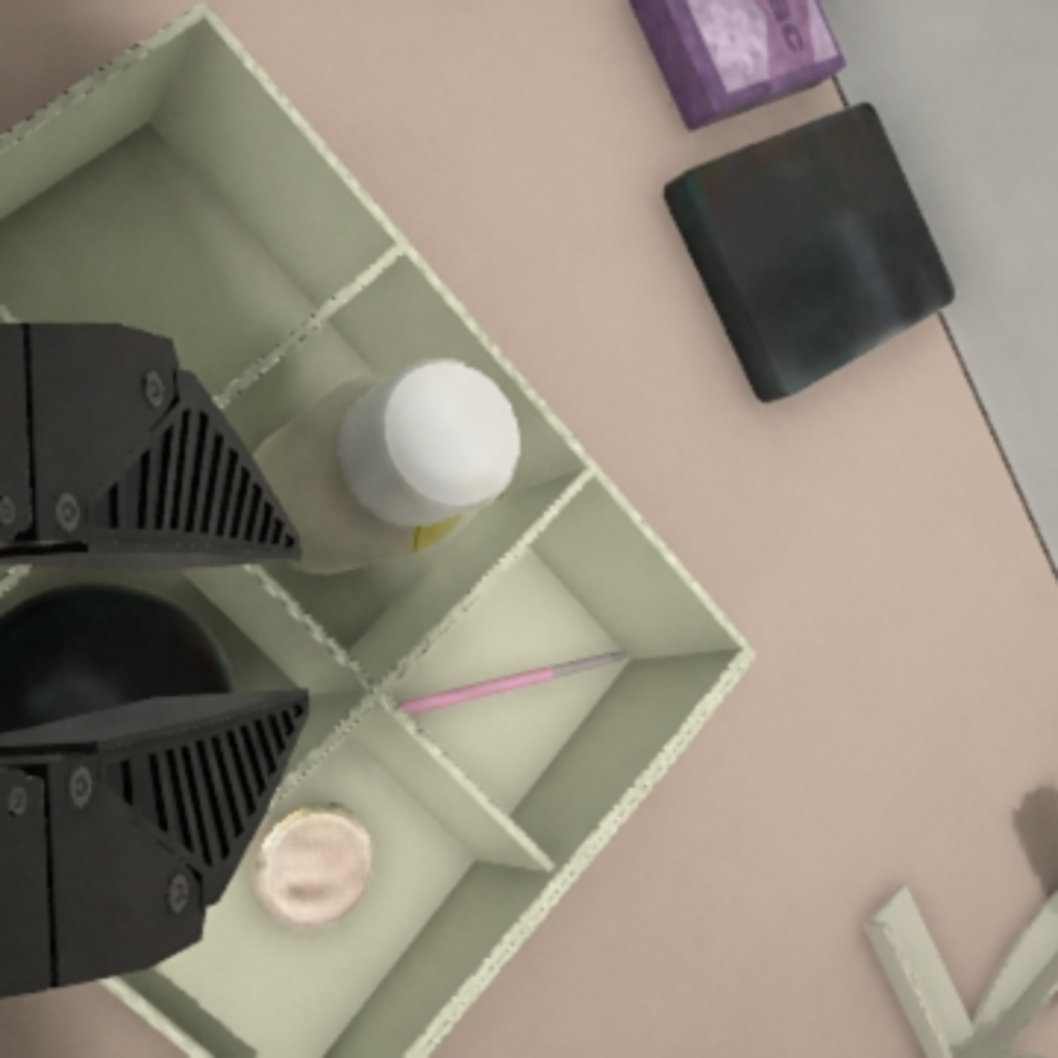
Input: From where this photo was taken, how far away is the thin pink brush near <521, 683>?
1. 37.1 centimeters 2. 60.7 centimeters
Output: 1. 37.1 centimeters
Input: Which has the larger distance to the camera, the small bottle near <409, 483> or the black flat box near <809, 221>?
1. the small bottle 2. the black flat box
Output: 2. the black flat box
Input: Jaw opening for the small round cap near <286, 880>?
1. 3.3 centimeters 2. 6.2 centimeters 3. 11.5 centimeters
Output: 1. 3.3 centimeters
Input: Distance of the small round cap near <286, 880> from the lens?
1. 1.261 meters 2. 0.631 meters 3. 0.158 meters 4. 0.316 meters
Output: 4. 0.316 meters
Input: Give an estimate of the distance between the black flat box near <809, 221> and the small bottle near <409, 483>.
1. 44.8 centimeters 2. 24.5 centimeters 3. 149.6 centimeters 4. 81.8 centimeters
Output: 2. 24.5 centimeters
